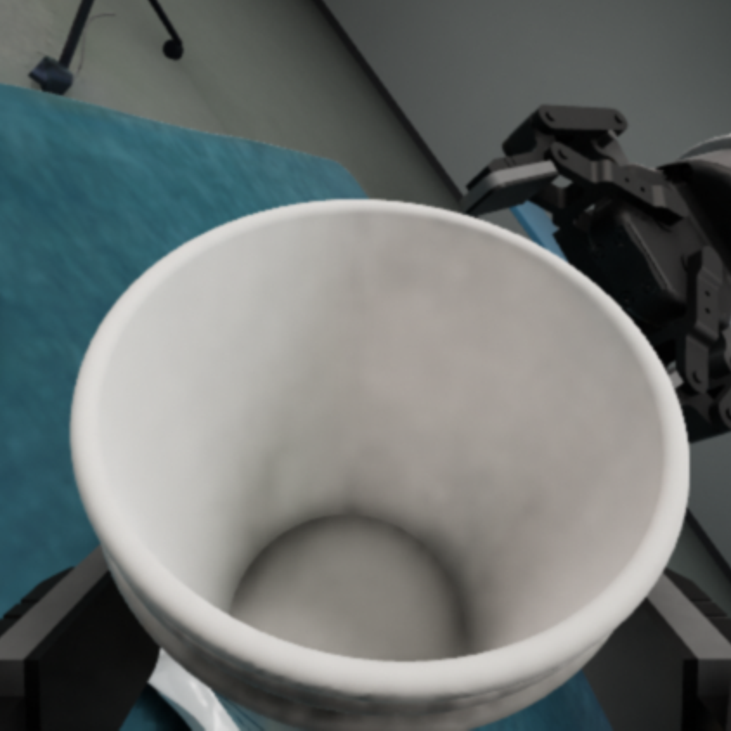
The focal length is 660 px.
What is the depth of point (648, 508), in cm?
7.4
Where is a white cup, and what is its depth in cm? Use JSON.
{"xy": [468, 491], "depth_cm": 13.4}
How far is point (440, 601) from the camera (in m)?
0.14
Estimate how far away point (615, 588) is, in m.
0.06
